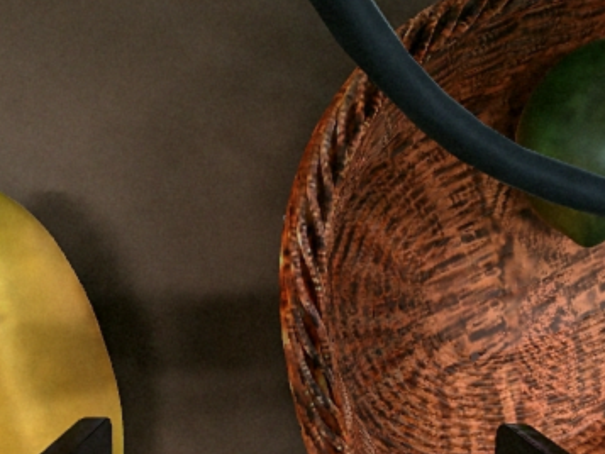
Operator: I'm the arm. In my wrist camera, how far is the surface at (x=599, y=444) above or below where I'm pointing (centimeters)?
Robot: 5.3 down
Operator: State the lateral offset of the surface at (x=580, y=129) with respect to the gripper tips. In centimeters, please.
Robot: 10.9 to the right
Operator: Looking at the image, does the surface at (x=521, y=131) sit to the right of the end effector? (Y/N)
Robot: Y
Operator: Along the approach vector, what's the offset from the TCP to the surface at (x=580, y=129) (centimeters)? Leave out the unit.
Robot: 7.0
